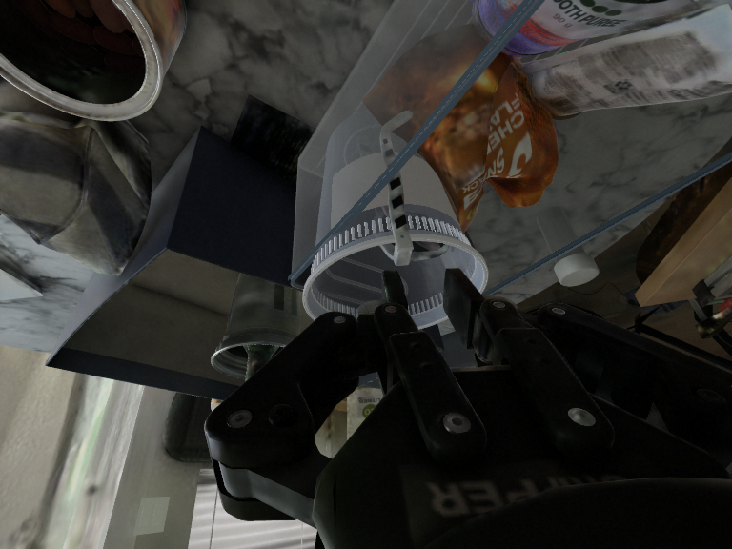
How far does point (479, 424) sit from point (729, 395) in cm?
6.3

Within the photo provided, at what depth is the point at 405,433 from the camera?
0.077m

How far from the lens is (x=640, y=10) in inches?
5.87

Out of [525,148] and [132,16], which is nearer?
[132,16]

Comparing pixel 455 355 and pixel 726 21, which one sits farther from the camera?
pixel 455 355

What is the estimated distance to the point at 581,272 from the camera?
345 mm

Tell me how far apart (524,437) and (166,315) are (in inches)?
19.30

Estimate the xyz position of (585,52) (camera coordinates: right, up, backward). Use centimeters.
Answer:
(11.1, 11.2, -17.9)

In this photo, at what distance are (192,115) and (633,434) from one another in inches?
12.35

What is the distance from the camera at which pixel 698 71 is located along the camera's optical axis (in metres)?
0.154

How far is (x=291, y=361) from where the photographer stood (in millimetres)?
98

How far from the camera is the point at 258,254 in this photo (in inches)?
10.13

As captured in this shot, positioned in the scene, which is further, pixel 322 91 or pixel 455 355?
pixel 455 355

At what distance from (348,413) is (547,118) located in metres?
1.847

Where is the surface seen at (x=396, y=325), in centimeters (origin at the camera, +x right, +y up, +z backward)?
(1.0, -1.6, -11.4)

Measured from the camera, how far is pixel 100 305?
0.862 feet

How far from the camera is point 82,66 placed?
0.215 m
